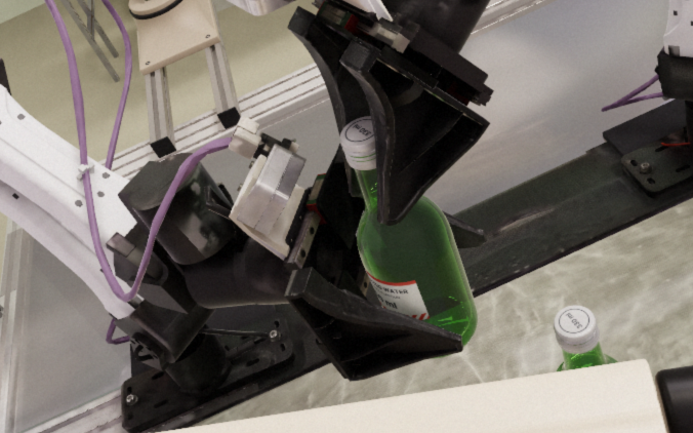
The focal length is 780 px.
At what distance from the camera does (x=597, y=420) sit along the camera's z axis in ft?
0.692

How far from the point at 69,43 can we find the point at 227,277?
0.233 m

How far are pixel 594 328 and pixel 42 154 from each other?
1.454ft

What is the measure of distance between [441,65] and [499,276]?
454 millimetres

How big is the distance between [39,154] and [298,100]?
61.6 centimetres

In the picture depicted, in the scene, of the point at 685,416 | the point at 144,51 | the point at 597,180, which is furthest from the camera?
the point at 144,51

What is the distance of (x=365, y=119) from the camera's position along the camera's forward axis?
0.457 meters

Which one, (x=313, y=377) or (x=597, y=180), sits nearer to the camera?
(x=313, y=377)

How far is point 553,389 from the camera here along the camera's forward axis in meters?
0.221

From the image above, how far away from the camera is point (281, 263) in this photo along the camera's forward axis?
21.43 inches

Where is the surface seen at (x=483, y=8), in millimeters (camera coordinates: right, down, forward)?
(75, -113, 425)

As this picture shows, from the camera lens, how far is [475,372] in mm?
755

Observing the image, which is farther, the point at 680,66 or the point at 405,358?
the point at 680,66

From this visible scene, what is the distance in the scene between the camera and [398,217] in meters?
0.470

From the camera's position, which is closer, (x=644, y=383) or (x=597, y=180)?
(x=644, y=383)

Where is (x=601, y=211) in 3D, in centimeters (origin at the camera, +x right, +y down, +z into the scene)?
(27.5, -0.5, 84.0)

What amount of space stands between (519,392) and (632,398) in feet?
0.101

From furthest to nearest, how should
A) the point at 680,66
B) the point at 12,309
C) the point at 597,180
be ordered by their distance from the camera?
the point at 12,309
the point at 597,180
the point at 680,66

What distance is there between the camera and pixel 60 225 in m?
0.721

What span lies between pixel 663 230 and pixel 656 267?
0.049 metres

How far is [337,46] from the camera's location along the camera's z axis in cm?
43.9

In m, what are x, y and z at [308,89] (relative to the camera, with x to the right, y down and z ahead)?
(-0.060, -0.198, 1.221)

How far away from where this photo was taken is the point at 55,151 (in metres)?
0.637
